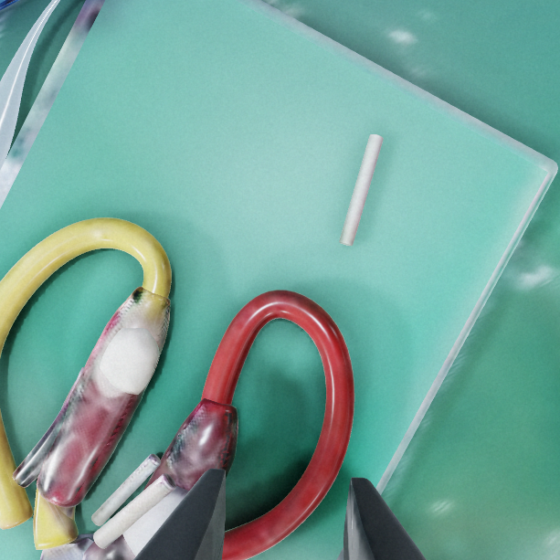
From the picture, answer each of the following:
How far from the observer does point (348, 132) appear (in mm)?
204

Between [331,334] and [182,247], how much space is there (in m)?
0.06

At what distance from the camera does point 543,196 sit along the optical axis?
0.20 meters

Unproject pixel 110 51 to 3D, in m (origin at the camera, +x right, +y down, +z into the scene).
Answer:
(-0.058, -0.078, 0.206)

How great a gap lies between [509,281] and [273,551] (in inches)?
4.78

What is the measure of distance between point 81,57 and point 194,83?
0.04 meters

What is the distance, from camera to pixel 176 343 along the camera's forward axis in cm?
20.4

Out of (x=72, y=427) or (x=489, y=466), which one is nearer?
(x=72, y=427)

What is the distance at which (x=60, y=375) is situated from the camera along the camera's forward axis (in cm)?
20.4

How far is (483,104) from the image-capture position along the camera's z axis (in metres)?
0.21

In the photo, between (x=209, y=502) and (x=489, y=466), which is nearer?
(x=209, y=502)

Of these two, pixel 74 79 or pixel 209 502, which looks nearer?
pixel 209 502

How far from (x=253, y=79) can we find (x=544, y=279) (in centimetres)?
12.1

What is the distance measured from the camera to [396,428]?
7.92 inches

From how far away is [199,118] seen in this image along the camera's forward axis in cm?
20.5

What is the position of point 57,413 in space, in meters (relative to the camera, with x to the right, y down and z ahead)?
(-0.075, 0.045, 0.204)

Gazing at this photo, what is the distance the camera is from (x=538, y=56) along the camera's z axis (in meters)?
0.21
